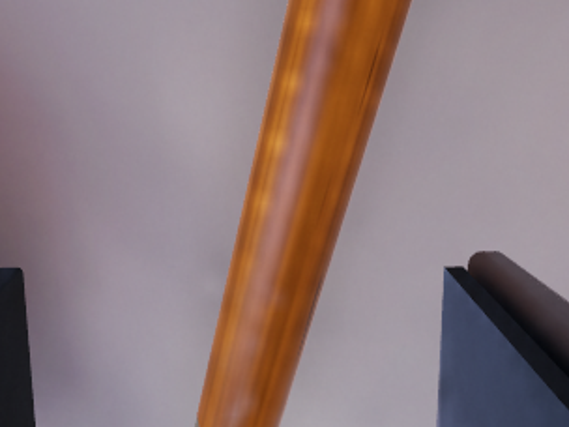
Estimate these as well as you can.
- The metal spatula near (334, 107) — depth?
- 12 cm
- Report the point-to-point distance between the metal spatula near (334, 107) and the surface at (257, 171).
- 2 cm
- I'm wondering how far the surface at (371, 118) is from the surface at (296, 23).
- 2 cm
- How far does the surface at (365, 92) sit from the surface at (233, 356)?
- 6 cm
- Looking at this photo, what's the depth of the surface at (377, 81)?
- 12 cm
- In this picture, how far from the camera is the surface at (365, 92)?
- 12 cm
